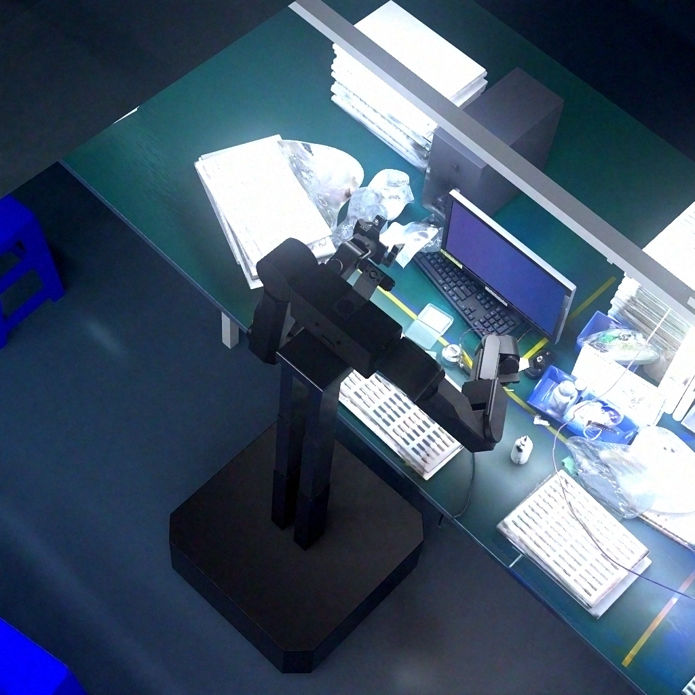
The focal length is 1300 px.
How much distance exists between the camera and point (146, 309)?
15.107ft

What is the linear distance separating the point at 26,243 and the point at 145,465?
0.82 meters

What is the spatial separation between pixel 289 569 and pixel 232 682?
15.47 inches

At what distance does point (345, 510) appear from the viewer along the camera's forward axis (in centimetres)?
398.6

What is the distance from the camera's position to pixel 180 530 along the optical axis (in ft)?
12.84

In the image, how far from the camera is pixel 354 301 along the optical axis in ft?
10.07

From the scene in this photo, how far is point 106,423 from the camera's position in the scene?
435.4 cm

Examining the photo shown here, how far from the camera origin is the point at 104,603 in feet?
13.21

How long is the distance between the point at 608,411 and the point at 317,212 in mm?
1007

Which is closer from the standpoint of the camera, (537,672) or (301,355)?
(301,355)

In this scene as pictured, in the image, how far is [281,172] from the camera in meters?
3.86

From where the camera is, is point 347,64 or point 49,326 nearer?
point 347,64

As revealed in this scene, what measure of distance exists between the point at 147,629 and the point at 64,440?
71.7 cm

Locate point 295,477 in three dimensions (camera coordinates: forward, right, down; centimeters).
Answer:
(368.9, -14.7, 36.8)

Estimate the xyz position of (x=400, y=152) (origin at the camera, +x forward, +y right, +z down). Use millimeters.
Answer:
(4083, 167, -612)

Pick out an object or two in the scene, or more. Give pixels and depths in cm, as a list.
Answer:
- stacked trays (283, 212): 377.9 cm
- clear plastic box (429, 334): 373.3 cm
- clear plastic bag (633, 470): 347.9 cm
- monitor (464, 240): 366.8 cm

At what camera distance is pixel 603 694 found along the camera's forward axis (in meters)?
3.98

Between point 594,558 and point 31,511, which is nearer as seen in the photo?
point 594,558
